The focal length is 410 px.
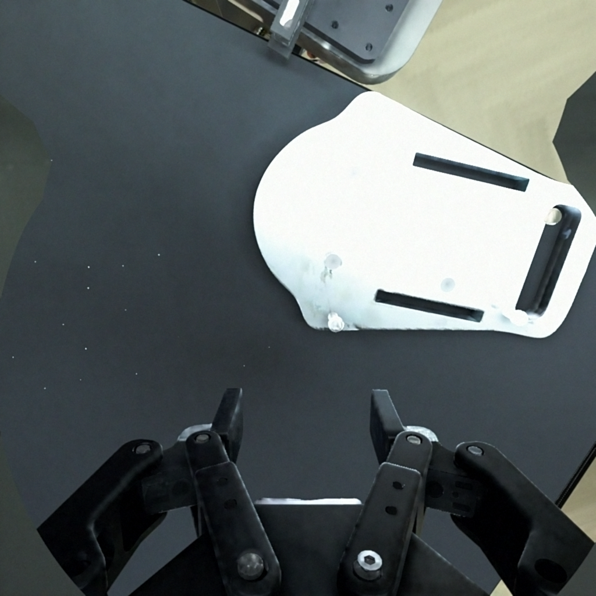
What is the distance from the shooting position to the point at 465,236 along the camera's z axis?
33.3 cm

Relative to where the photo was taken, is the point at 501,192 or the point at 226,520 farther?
the point at 501,192

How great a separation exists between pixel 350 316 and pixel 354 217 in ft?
0.269

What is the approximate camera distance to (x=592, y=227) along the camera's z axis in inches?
13.19

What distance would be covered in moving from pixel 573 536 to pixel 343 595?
0.059m

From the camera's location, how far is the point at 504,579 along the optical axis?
4.48 inches

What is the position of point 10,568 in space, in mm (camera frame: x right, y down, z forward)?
(-10, 9, 14)

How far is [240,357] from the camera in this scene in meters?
0.375

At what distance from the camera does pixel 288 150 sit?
1.018 feet

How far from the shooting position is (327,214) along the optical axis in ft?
1.062

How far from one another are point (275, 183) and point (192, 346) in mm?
163

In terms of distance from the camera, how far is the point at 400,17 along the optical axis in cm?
31.8

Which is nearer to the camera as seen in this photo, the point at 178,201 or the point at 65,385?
the point at 178,201

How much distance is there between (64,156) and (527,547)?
37.2 cm

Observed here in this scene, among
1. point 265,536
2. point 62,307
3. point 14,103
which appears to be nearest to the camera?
point 265,536

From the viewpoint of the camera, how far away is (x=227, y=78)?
0.315 metres

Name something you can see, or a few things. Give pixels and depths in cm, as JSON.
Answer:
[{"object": "white metal plate", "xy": [370, 231], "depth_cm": 32.8}]

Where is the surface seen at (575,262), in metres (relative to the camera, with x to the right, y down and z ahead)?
(0.232, -0.030, 0.342)
